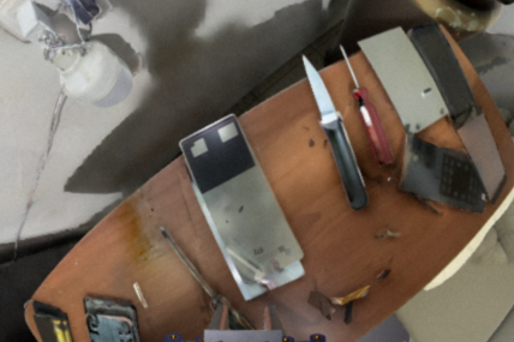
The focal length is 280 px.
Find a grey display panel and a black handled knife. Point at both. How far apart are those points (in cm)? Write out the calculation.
Grey display panel: pixel (256, 255), depth ~ 25.9 cm
Black handled knife: pixel (358, 202), depth ~ 25.4 cm
Difference in the image plane ~ 11.2 cm
Depth difference = 25.9 - 25.4 = 0.5 cm
Total distance = sqrt(difference in the image plane**2 + depth difference**2) = sqrt(11.2**2 + 0.5**2) = 11.2 cm
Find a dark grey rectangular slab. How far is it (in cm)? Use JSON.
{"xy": [419, 36], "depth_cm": 27.4}
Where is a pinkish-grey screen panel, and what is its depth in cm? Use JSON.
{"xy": [488, 171], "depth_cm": 26.2}
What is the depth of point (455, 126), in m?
0.26
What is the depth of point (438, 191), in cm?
26.2
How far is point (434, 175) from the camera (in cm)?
26.3
